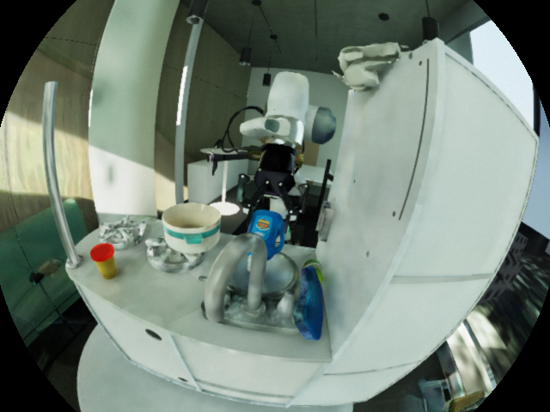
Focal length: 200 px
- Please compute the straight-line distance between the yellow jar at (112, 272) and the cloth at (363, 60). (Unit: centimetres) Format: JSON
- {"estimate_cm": 52.0}
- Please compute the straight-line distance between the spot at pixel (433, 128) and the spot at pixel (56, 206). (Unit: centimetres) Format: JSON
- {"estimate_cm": 52.4}
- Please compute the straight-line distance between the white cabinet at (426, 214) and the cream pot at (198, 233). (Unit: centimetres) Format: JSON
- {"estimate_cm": 33.6}
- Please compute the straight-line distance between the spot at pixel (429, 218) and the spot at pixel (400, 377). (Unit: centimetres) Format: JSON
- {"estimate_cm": 45.0}
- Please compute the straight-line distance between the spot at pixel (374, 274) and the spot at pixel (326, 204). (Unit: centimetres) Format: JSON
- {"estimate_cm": 23.3}
